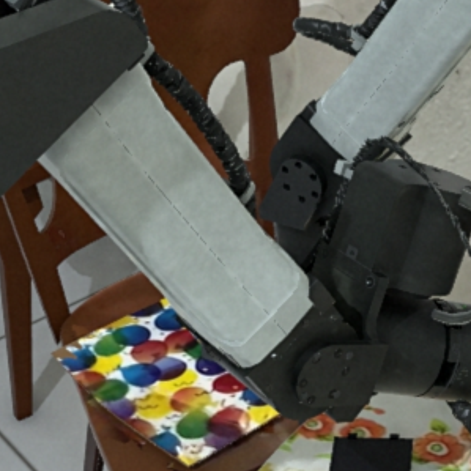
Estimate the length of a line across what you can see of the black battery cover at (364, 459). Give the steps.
True span ≈ 5.1 cm
Edges: (330, 459), (412, 459)
Span in pixels = 412 − 330 = 82 px
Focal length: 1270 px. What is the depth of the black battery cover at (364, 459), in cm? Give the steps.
Distance from the camera = focal length × true span ÷ span in pixels = 1270 × 5.1 ÷ 82 = 79.0 cm
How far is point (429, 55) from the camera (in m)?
0.772
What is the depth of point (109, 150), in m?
0.519
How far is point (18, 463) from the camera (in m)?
1.894
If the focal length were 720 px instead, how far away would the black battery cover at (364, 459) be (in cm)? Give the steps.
Distance from the camera = focal length × true span ÷ span in pixels = 720 × 5.1 ÷ 82 = 44.8 cm
